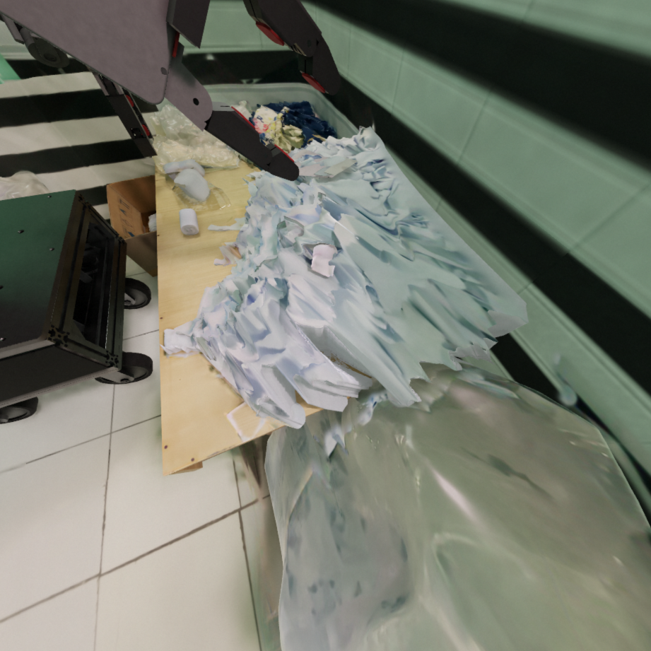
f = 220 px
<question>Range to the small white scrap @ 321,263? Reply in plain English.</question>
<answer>About 398 millimetres.</answer>
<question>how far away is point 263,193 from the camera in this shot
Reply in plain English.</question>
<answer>Depth: 581 millimetres.</answer>
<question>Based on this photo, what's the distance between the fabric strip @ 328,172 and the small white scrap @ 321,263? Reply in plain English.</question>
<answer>291 millimetres or so.</answer>
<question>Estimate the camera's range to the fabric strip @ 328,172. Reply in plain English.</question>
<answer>It's 536 millimetres away.</answer>
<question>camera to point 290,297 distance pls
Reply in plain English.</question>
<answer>The camera is 346 millimetres from point 290,297.</answer>
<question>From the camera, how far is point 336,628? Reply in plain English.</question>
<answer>367 millimetres, roughly.</answer>
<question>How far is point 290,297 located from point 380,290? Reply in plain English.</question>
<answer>~158 millimetres</answer>
